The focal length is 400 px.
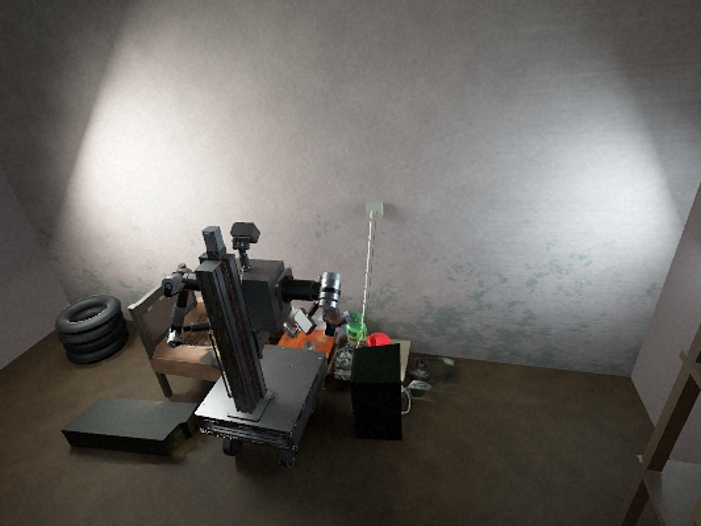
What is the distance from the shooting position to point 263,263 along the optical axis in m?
1.833

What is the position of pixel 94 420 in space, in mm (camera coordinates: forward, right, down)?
(2208, -1452, 891)

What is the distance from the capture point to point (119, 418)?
220.7 cm

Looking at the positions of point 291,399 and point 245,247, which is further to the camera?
point 291,399

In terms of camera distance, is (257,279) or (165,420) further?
(165,420)

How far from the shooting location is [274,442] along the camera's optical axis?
1.846 metres

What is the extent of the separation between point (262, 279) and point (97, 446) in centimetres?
149.6

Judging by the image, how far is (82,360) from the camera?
9.145 feet

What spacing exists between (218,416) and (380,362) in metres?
0.832

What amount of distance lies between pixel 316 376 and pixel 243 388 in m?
0.429

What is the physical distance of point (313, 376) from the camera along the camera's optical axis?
2060 mm

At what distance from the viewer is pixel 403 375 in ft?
7.885

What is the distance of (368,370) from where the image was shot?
202.5 cm

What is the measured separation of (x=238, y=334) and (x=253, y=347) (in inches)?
3.97

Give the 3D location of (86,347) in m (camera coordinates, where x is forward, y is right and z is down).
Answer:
(2.754, -1.869, 0.601)

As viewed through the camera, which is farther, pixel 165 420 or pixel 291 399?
pixel 165 420

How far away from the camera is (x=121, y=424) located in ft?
7.145
